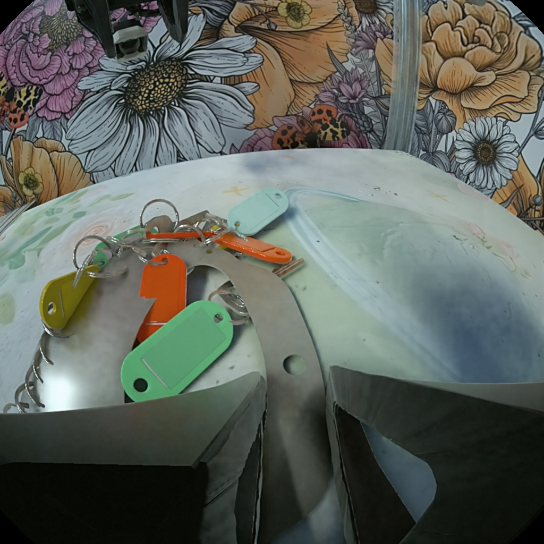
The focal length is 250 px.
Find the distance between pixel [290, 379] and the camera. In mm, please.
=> 80 mm
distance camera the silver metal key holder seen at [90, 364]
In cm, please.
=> 7.2 cm
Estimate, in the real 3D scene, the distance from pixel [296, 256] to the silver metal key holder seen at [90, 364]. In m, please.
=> 0.115 m
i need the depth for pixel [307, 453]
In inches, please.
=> 2.4 in
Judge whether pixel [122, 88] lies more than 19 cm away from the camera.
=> Yes
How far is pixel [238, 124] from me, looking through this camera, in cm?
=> 35.3 cm
